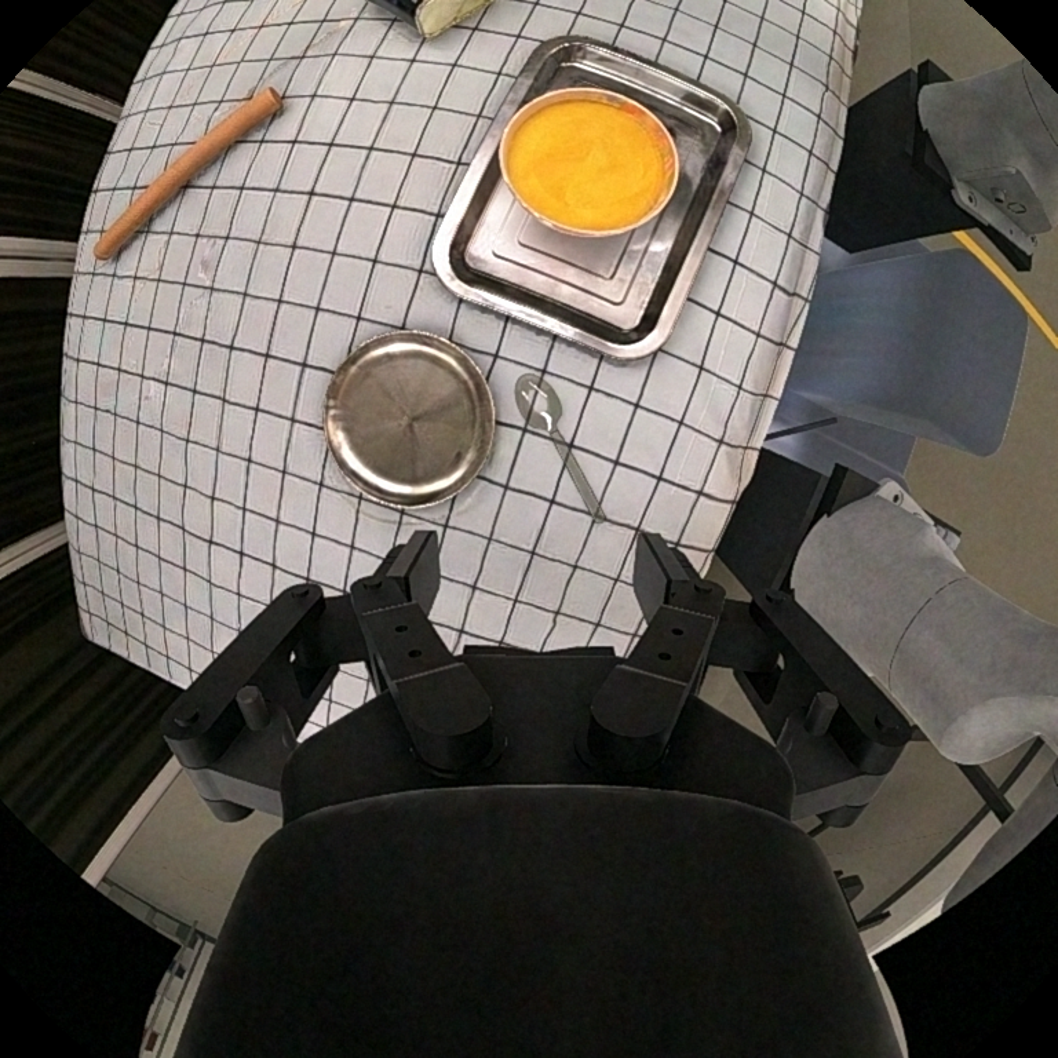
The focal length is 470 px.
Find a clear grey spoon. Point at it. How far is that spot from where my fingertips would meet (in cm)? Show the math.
Where the fingertips would meet: pixel (537, 557), depth ≈ 15.9 cm
Clear grey spoon: pixel (586, 493), depth ≈ 37.2 cm
Forward = object depth - fingertip depth = 37.2 - 15.9 = 21.3 cm
Right of the fingertips ≈ 4.3 cm
Down from the fingertips ≈ -3.8 cm
Distance = √(forward² + right² + down²) = √(21.3² + 4.3² + (-3.8)²) = 22.1 cm
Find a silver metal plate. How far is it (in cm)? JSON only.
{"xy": [418, 393], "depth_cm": 34.6}
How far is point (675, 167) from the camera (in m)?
0.23
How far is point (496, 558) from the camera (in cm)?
39.6
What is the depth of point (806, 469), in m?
0.39
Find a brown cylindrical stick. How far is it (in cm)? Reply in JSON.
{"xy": [252, 109], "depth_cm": 23.4}
